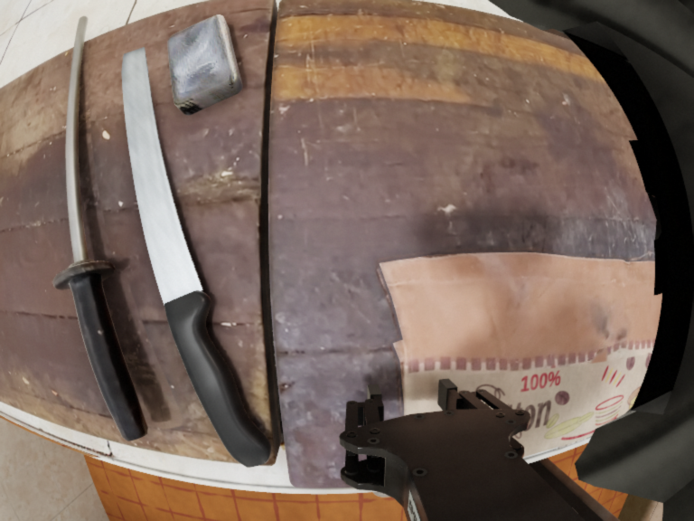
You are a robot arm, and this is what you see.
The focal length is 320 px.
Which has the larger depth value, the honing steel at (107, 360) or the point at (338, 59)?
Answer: point at (338, 59)
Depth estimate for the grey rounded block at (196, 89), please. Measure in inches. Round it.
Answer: 7
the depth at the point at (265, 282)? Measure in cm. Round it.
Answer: 22
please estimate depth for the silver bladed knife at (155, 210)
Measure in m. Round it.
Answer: 0.20
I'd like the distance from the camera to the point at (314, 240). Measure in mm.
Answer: 208
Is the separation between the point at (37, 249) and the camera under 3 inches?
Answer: Nope.
